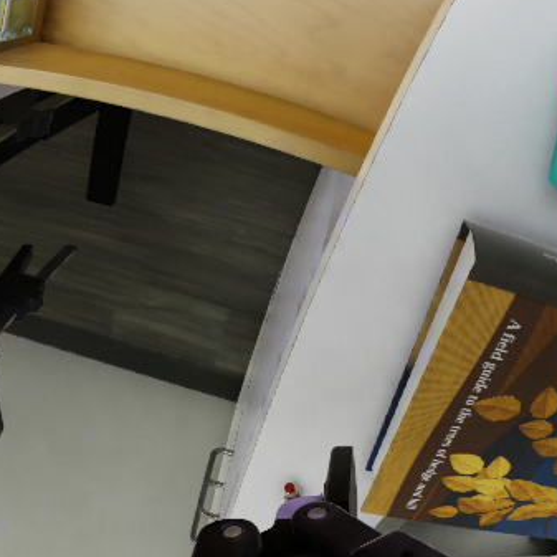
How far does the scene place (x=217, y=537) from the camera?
0.10m

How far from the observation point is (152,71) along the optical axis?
0.35 meters

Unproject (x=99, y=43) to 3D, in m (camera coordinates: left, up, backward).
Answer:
(0.145, 0.190, -0.367)

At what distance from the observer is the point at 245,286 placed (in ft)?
4.33

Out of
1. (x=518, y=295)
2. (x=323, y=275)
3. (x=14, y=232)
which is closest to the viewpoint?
(x=518, y=295)

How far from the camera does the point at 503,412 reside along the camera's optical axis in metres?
0.24

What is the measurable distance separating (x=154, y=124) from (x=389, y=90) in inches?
34.69

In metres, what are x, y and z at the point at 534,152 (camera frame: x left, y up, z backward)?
(-0.113, 0.064, -0.211)

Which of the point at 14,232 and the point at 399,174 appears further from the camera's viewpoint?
the point at 14,232

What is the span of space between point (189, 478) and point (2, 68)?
1.05 meters

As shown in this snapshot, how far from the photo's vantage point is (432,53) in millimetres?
200

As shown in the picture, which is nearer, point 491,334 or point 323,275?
point 491,334

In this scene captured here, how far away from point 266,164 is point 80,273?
1.992ft

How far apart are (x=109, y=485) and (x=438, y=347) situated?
3.485ft

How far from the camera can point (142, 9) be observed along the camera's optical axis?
0.35 meters

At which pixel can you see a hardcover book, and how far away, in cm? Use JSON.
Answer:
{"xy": [471, 400], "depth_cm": 23.8}

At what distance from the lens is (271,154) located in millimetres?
1131

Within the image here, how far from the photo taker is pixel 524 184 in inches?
8.66
